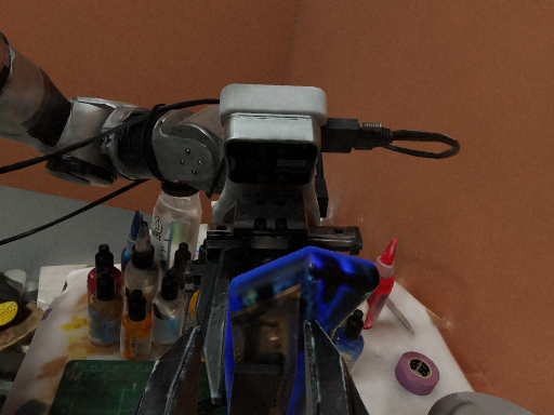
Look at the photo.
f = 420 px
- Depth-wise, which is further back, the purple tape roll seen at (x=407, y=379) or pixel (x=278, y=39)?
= pixel (x=278, y=39)
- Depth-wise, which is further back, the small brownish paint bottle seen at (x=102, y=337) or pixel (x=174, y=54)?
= pixel (x=174, y=54)
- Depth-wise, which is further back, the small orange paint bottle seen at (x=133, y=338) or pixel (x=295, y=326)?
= small orange paint bottle seen at (x=133, y=338)
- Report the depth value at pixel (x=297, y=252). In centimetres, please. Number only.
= 12.2
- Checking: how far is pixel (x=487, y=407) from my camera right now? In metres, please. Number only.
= 0.383
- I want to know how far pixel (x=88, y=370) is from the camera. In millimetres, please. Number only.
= 391
